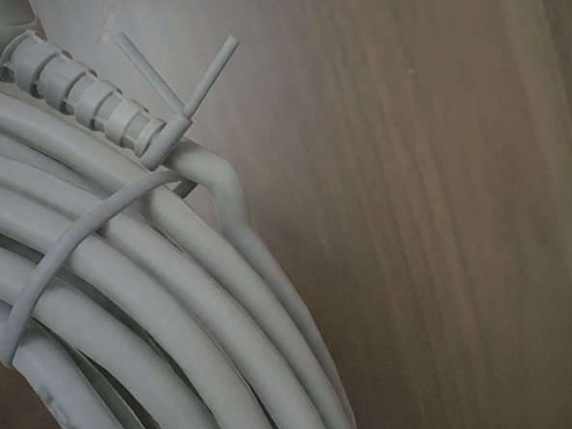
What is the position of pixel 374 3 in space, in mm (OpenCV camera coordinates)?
(28, -68, 183)

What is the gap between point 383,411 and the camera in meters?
0.18

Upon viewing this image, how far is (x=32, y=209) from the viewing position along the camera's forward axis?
61mm

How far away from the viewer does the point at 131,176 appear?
0.226ft

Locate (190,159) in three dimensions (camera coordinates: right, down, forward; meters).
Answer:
(-0.012, -0.007, 0.074)

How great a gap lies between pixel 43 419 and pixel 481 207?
0.513ft

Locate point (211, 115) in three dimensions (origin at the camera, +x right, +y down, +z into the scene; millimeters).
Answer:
(-24, -32, 184)

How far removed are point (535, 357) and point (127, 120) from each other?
0.16 m

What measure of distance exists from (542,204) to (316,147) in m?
0.07

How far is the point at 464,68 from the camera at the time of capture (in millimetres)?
183

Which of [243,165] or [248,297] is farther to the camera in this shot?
[243,165]

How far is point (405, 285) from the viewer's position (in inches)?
7.23

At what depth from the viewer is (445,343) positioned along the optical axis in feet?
0.60

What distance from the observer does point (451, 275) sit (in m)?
0.18

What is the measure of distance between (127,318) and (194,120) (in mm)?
120

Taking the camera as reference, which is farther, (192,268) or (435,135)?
(435,135)

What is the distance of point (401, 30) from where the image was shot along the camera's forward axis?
0.18 metres

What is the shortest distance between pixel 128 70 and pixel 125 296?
140 mm

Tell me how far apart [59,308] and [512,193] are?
0.16m

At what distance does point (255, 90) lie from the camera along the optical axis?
0.18 metres

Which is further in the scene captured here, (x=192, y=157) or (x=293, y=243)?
(x=293, y=243)
